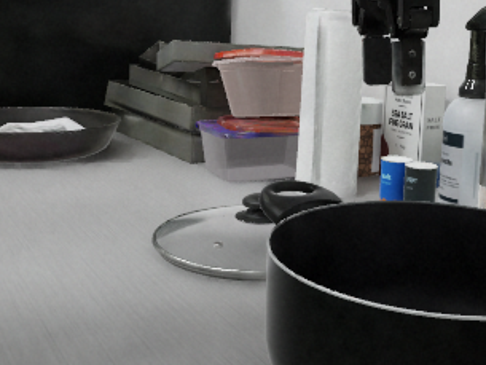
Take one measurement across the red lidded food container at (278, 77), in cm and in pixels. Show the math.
Real span ≈ 9.4 cm
Edge pixels: (258, 57), (258, 115)
Apparent span = 115 − 57 = 58 px
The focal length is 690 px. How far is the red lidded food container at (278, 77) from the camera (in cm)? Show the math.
Distance from the camera = focal length × real span ÷ apparent span = 690 × 9.4 ÷ 58 = 111.8 cm
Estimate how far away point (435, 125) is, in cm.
109.5
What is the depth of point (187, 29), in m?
1.639
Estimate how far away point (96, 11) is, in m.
1.512
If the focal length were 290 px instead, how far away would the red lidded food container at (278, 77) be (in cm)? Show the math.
Distance from the camera = focal length × real span ÷ apparent span = 290 × 9.4 ÷ 58 = 47.0 cm
